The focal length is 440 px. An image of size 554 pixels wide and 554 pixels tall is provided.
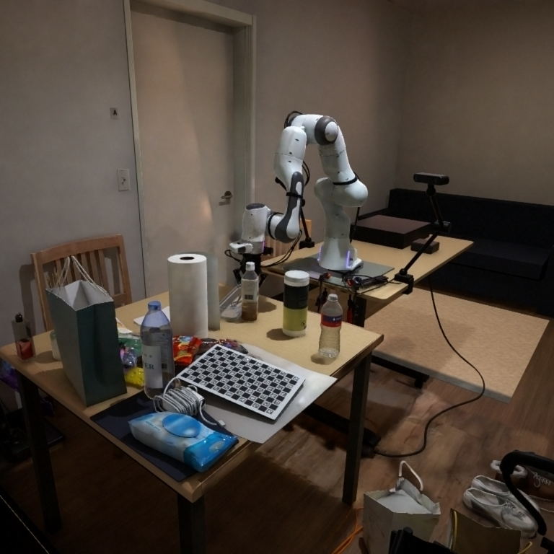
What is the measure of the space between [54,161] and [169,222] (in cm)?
87.0

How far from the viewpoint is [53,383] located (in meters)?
1.216

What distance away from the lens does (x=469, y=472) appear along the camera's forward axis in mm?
1980

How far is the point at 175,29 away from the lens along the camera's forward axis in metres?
2.532

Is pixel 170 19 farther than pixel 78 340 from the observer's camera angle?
Yes

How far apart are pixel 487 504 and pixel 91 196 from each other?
2.229 m

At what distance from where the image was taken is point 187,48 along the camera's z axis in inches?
103.39

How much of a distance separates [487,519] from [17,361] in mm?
1798

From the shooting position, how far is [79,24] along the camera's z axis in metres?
1.984

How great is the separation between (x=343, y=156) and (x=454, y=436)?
148.6cm

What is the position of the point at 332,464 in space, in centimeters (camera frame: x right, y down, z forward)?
(25.3, 85.0, 200.0)

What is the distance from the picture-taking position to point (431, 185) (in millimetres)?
1533

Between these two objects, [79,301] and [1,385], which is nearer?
[79,301]

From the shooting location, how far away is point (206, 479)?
903 millimetres

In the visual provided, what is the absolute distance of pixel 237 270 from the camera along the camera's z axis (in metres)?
1.708

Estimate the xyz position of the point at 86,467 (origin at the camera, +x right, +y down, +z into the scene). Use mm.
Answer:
(-841, 837, 1947)

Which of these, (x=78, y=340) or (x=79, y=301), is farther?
(x=79, y=301)

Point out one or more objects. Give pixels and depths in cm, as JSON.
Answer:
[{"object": "perfume bottle", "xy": [23, 329], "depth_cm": 128.4}, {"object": "wooden chair", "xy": [62, 250], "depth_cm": 211.2}, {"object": "clear tall bottle", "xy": [163, 362], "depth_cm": 110.6}, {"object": "paper shopping bag", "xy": [86, 315], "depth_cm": 105.5}]
